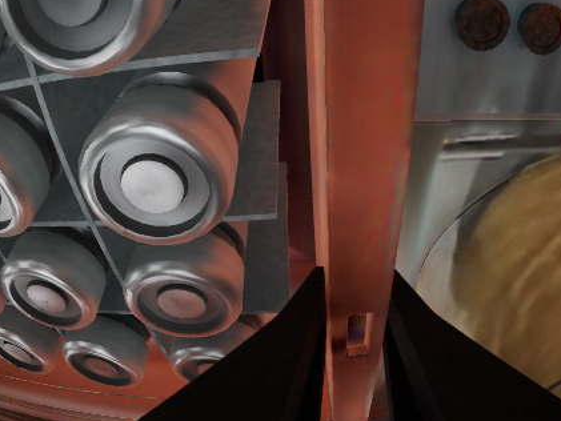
- How far from the camera would you say point (277, 13) is, in millimetres? Tell me briefly.
- 137 mm or so.
- In this image, is point (11, 149) over 30 mm away from the camera? Yes or no?
- Yes
- When you look at this picture and think about how far things are from the camera, which would you say is nearer, point (193, 376) or point (393, 248)? Tell me briefly.
- Point (393, 248) is closer.
